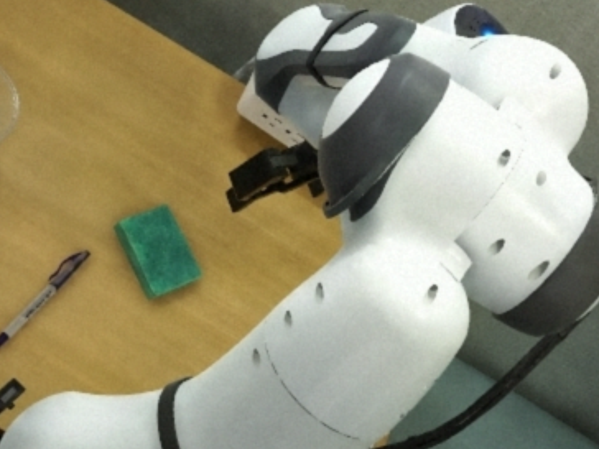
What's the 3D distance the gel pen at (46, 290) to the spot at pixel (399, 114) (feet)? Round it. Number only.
3
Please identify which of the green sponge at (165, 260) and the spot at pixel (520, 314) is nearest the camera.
spot at pixel (520, 314)
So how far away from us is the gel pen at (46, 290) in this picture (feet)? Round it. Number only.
8
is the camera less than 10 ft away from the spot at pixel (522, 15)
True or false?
True
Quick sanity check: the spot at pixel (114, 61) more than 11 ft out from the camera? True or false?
False
